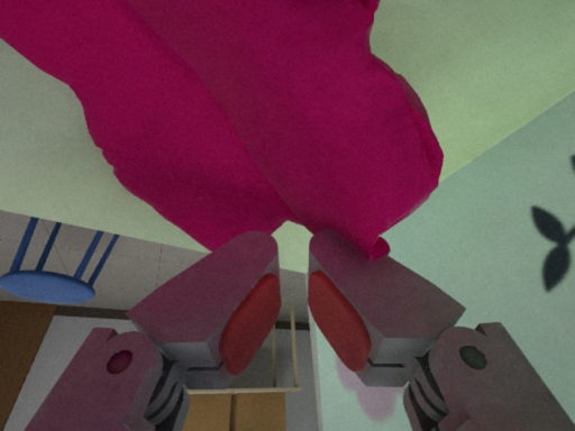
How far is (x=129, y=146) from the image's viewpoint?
17.1cm

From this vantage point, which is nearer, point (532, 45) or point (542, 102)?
point (532, 45)

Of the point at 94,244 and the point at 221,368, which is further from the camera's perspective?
the point at 94,244

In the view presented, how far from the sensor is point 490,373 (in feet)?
0.212

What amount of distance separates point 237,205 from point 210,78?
0.266 feet

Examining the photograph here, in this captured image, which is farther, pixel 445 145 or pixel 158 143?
pixel 445 145

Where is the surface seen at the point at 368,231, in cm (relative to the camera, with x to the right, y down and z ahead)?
(2.5, 0.5, 8.3)

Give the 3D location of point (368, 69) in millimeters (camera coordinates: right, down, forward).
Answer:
(17, -31, 58)

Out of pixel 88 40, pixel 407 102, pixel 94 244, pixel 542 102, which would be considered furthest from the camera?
pixel 94 244

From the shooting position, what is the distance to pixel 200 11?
6.6cm

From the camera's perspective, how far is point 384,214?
7.6 centimetres

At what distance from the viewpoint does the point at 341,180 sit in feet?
0.260

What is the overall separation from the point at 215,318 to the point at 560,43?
23.7 centimetres

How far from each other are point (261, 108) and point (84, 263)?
133.5cm

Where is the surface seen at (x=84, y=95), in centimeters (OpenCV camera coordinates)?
(-10.0, -5.9, 13.6)

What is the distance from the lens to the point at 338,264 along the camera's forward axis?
9.3cm

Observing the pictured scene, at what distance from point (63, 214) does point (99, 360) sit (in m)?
0.266

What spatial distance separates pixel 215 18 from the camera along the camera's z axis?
64 millimetres

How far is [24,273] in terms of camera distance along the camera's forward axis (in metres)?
0.992

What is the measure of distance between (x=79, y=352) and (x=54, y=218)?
10.63 inches

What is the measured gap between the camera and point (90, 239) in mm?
1652

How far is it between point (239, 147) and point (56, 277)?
1257 mm

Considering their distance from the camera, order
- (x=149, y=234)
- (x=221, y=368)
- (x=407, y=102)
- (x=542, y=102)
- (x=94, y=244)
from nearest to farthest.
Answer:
(x=407, y=102) < (x=221, y=368) < (x=542, y=102) < (x=149, y=234) < (x=94, y=244)
